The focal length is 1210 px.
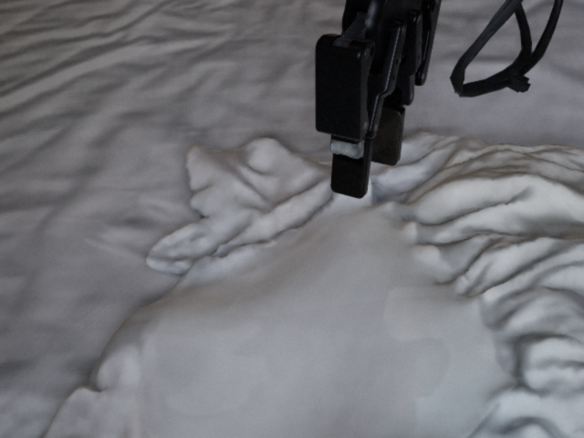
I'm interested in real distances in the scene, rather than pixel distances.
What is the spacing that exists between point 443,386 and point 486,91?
175 mm

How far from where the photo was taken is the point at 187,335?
0.81 m

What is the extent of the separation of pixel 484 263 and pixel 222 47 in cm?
49.4

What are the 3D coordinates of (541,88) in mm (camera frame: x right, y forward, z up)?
(219, 1057, 115)

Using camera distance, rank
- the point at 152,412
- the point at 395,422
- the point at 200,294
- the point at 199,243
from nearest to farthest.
the point at 395,422, the point at 152,412, the point at 200,294, the point at 199,243

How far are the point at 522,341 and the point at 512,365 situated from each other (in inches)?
0.60

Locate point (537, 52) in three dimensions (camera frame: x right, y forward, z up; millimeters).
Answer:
(152, 744, 103)

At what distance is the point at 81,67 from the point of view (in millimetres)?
1197

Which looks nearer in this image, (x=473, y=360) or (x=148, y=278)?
(x=473, y=360)

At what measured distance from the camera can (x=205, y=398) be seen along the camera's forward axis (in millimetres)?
765

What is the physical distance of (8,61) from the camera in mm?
1228

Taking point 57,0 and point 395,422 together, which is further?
point 57,0

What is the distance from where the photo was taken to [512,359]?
716mm

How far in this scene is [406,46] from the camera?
0.70m

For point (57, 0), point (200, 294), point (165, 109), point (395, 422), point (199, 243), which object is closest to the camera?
point (395, 422)

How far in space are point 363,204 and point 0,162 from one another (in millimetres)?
369

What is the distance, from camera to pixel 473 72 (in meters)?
1.09

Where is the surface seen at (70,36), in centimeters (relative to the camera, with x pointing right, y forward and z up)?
(-22.9, 124.9, 18.9)

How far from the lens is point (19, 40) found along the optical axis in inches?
49.55

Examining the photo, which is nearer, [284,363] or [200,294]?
[284,363]

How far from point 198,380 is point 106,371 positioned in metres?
0.07

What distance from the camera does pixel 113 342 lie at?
0.81 meters

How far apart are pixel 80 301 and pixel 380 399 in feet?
0.96
